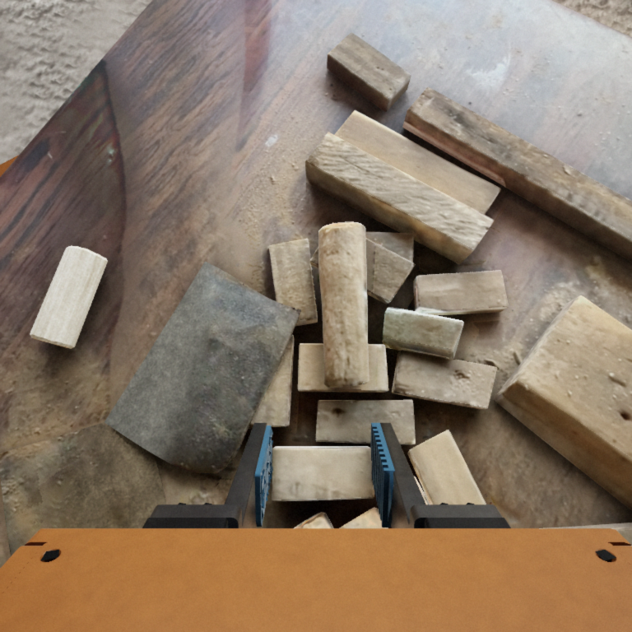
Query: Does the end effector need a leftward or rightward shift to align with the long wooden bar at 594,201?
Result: I'd say right.
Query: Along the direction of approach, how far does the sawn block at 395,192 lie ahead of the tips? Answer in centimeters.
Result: About 4.9 centimeters along the axis.
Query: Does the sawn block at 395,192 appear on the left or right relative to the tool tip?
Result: The sawn block at 395,192? right.
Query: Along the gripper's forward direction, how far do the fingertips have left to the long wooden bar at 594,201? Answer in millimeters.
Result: The long wooden bar at 594,201 is 55 millimeters ahead.
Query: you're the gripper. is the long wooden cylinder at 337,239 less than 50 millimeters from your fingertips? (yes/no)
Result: no
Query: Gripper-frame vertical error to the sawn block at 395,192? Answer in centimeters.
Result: Move 11.6 centimeters up.
